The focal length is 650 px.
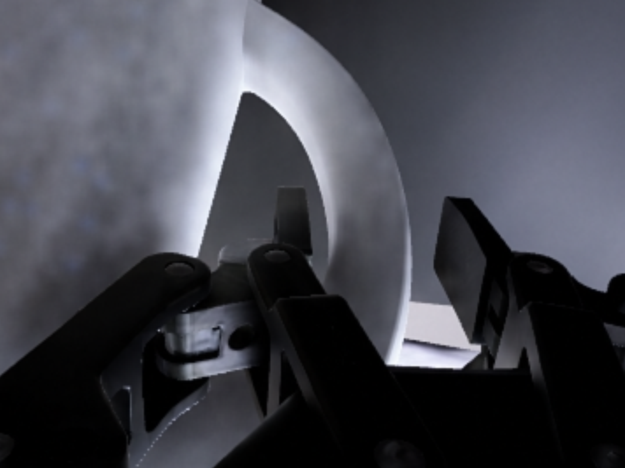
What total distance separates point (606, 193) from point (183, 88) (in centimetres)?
21.4

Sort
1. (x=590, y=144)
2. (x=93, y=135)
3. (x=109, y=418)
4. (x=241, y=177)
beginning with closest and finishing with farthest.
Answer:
1. (x=109, y=418)
2. (x=93, y=135)
3. (x=590, y=144)
4. (x=241, y=177)

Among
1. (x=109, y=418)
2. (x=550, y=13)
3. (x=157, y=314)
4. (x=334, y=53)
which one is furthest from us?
(x=334, y=53)

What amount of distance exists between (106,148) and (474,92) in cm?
15.7

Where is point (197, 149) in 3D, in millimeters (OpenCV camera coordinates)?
(-28, -21, 160)

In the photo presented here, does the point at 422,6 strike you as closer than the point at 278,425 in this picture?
No

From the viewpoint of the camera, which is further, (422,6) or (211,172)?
(422,6)

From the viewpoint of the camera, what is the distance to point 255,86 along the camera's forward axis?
0.20 meters

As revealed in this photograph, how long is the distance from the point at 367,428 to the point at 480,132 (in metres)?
0.21

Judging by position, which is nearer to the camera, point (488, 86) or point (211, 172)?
point (211, 172)

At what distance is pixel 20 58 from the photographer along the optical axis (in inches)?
4.80

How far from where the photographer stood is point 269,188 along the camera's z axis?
333mm

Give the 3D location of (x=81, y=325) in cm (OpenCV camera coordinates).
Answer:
(-3.5, 1.4, 10.0)

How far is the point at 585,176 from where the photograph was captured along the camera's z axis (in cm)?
28.3

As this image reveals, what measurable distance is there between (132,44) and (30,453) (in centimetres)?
9.3

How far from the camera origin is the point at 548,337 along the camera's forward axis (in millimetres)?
99

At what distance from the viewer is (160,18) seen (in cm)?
14.8

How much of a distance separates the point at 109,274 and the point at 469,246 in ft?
0.26

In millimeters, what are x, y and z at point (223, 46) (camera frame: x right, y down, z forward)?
(-24, -50, 172)

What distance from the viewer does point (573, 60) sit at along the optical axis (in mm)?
224

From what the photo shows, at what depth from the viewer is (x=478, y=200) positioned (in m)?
0.31

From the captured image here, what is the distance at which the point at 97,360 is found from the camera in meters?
0.09

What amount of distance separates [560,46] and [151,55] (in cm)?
14.2
